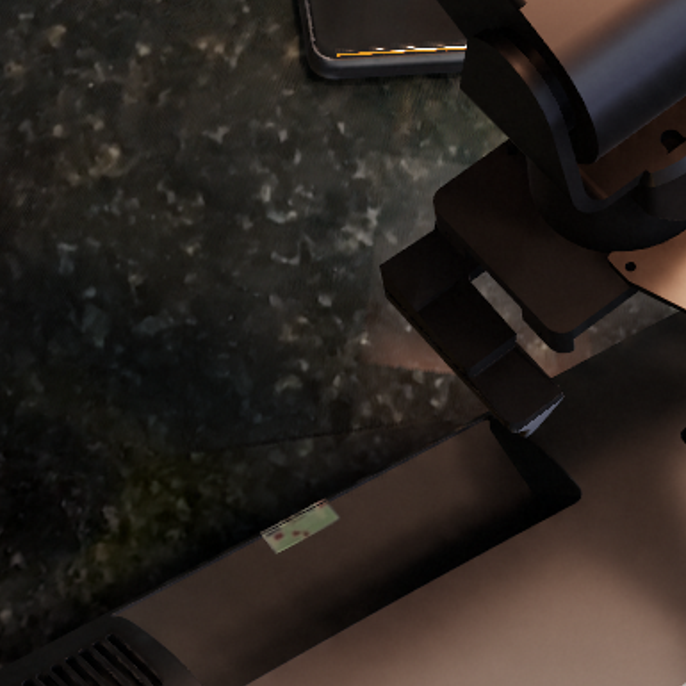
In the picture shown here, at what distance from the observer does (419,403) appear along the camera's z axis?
110.2cm

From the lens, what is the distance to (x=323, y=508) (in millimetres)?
1056

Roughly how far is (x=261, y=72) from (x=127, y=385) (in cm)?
14.5

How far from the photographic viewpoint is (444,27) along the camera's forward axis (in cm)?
117.8

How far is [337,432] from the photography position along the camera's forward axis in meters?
1.093

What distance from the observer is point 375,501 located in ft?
3.476

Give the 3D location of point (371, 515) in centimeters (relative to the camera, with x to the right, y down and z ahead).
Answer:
(0.9, 5.7, 105.6)

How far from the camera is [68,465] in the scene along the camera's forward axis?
1079mm

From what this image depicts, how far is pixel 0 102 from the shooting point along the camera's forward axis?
3.809 feet

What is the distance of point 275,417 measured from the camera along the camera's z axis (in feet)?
3.592

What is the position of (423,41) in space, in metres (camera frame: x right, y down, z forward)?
(0.029, -0.110, 1.174)

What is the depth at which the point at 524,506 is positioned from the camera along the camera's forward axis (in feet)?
3.485

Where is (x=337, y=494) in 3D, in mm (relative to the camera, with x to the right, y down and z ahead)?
(-2, 50, 1060)
